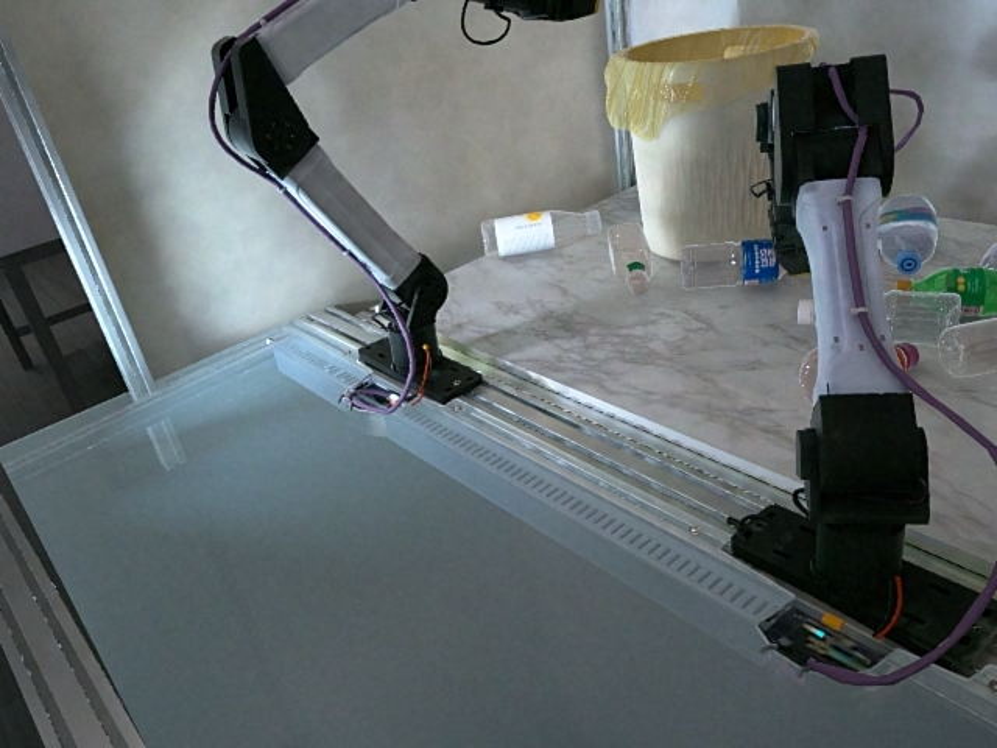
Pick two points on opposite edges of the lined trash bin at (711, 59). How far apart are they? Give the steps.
Physical size ≈ 30.5 cm
Opposite edges: (606, 109), (787, 25)
Apparent size = √((787 - 606)² + (109 - 25)²) = 200 px
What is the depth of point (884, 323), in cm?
62.7
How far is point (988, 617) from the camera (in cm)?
59.2
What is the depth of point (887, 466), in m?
0.586
